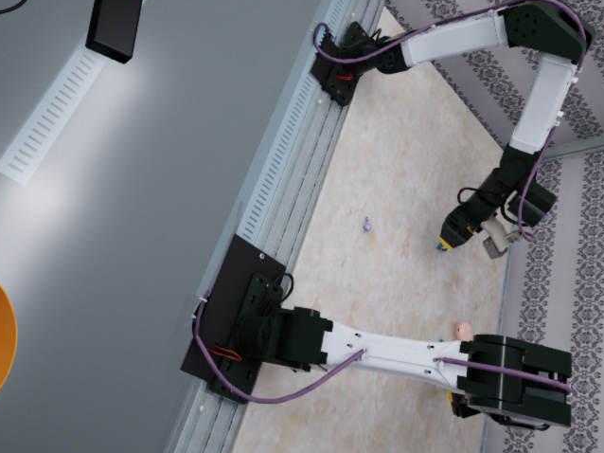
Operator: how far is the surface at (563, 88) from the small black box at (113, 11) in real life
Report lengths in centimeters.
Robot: 70.8
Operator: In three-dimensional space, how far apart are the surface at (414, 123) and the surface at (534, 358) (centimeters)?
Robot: 72.1
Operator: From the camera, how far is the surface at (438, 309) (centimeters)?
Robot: 122.0
